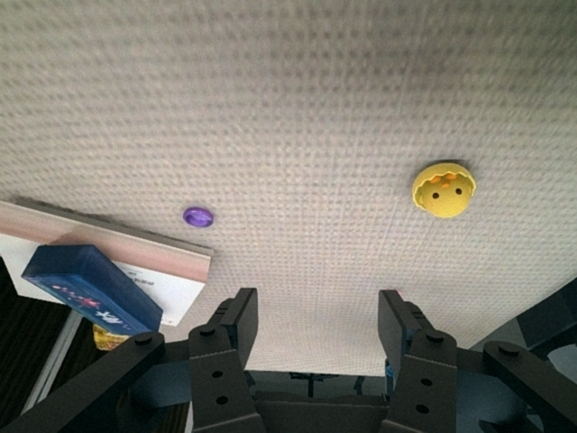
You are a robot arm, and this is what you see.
Checking: how far is the dark blue long box near (x=63, y=269) from my camera right now? Report lengths in inches.
11.6 inches.

From the camera's viewpoint, is the spot at pixel (x=51, y=234) closer in than the small yellow toy chick near (x=437, y=195)? Yes or no?
No.

Estimate how far from the lens the spot at pixel (x=4, y=223) is. Report lengths in inches.
12.1 inches.

Judging from the image, how far is the small yellow toy chick near (x=437, y=195) from the dark blue long box near (x=63, y=269)? Report lengths in inches.
12.7 inches.

How far is the spot at pixel (x=26, y=216) from me, looking through this camera? Report lengths in inches.
12.5 inches.

Which one is closer to the lens, the spot at pixel (x=499, y=425) or the spot at pixel (x=38, y=222), in this image?
The spot at pixel (x=499, y=425).

Find the distance between the spot at pixel (x=437, y=399) and the camera. Report lengths in inches.
2.7 inches.

